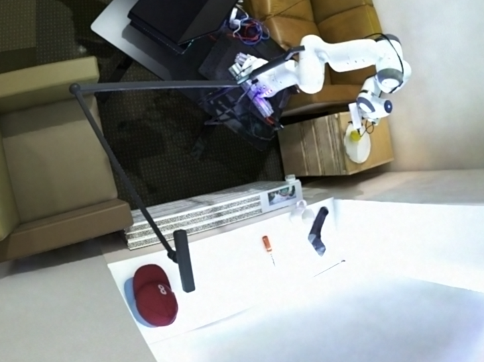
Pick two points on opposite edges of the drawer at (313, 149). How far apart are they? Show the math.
Actual span ≈ 38.4 cm
Edge pixels: (308, 119), (318, 175)
Span in the image = √((318 - 308)² + (175 - 119)²) = 57 px
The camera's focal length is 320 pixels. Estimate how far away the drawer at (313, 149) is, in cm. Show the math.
Depth = focal length × actual span / span in the image = 320 × 38.4 / 57 = 215.6 cm
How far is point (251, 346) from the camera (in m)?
1.051
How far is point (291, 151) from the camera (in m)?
2.317
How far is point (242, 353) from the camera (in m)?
1.016
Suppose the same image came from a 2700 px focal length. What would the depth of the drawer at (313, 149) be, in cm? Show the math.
Depth = focal length × actual span / span in the image = 2700 × 38.4 / 57 = 1818.9 cm
